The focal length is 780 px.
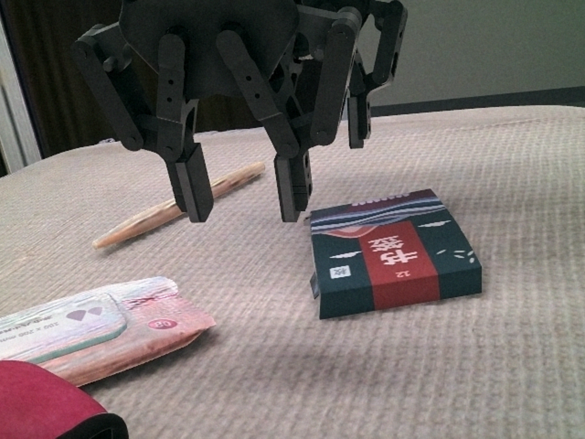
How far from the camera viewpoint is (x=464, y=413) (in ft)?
1.120

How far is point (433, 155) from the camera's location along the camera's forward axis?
2.503ft

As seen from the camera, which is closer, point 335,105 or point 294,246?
point 335,105

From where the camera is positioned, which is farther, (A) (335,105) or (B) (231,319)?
(B) (231,319)

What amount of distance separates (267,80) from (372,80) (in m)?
0.230

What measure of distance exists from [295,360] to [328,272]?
8.1 centimetres

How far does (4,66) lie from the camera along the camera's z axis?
3.455 feet

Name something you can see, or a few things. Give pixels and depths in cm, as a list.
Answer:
- tapered wooden stick (151, 218): 65.8 cm

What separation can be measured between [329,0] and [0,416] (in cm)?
38.6

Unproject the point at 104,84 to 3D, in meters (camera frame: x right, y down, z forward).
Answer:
(-0.089, -0.064, 0.368)

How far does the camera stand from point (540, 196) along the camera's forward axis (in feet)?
1.975

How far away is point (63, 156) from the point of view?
1.036 m

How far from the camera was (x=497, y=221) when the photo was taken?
0.563 meters

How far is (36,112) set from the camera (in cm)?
108.9

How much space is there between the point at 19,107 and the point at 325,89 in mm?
827

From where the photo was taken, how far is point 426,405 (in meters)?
0.352

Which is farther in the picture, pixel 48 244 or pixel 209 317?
pixel 48 244

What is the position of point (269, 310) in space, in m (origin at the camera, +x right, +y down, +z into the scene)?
(-0.014, 0.056, 0.475)
